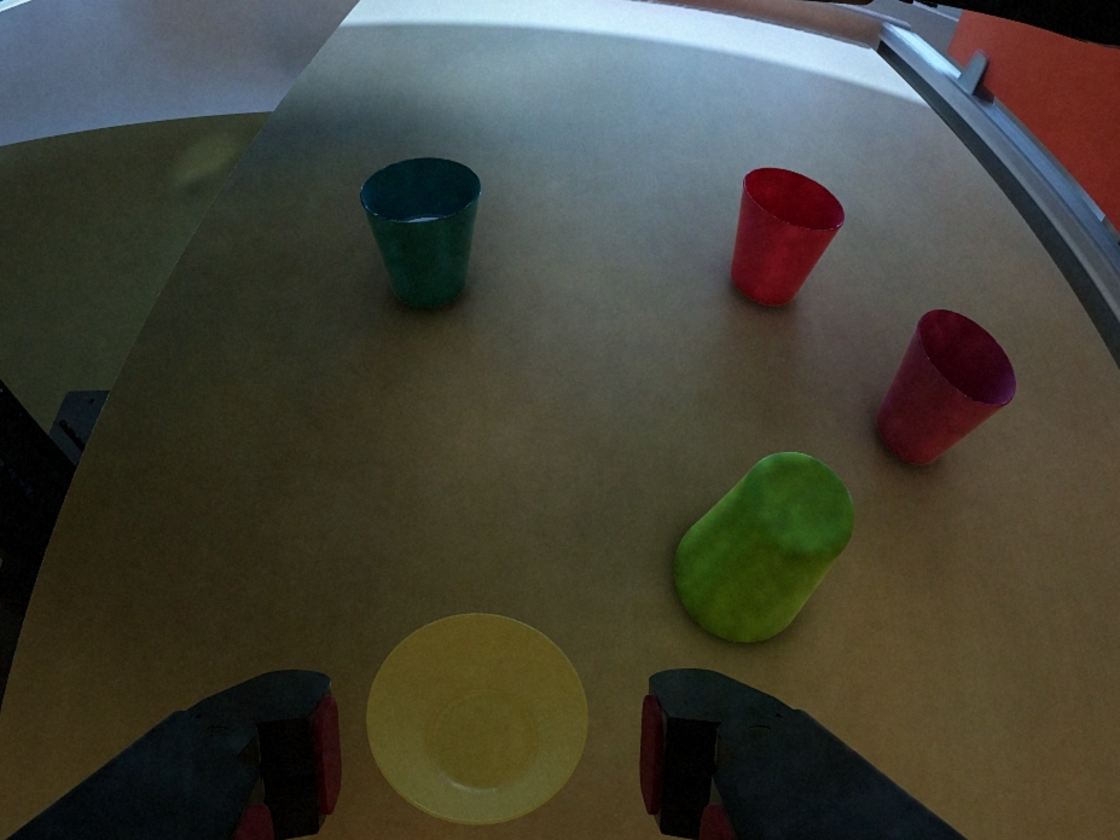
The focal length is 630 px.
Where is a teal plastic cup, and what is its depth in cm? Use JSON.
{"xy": [434, 242], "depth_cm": 36.6}
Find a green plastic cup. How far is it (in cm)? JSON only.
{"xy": [807, 511], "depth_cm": 24.2}
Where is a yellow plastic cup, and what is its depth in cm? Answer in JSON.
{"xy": [454, 735], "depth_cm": 26.4}
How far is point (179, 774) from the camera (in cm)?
10.3
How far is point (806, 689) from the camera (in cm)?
27.5
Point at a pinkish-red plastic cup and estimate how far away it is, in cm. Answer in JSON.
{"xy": [796, 206], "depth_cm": 41.5}
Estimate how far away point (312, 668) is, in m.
0.283
